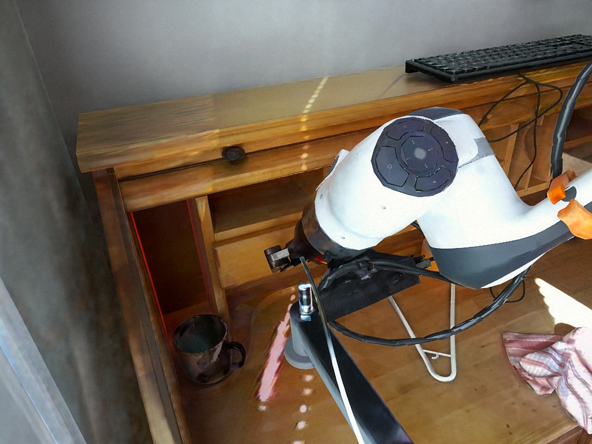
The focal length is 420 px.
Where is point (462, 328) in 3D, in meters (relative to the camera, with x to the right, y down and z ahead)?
(0.186, 0.119, 0.465)

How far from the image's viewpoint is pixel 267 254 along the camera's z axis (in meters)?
0.54

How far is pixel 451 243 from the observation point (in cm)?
38.9

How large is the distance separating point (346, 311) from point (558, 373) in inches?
16.70

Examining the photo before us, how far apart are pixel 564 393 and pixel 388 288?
387 millimetres

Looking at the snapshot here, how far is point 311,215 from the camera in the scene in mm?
441

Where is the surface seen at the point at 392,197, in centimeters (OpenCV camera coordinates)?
(7.6, -1.9, 32.7)

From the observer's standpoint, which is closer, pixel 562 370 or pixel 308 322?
pixel 308 322

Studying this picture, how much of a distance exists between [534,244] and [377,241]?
14.0 cm

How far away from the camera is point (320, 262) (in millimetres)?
511

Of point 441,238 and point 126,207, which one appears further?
point 126,207

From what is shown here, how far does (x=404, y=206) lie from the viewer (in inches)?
13.01

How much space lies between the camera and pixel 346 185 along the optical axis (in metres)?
0.36

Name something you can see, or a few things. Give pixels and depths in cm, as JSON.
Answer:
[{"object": "white hanger", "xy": [443, 378], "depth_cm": 67.6}, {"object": "black cable", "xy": [481, 121], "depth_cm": 68.8}, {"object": "dark cup", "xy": [206, 362], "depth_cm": 64.3}, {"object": "black keyboard", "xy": [457, 70], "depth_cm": 68.4}]

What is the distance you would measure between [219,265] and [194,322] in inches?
5.01

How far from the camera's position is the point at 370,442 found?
21.4cm

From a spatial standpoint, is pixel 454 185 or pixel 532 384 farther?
pixel 532 384

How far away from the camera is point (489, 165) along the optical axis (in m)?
0.39
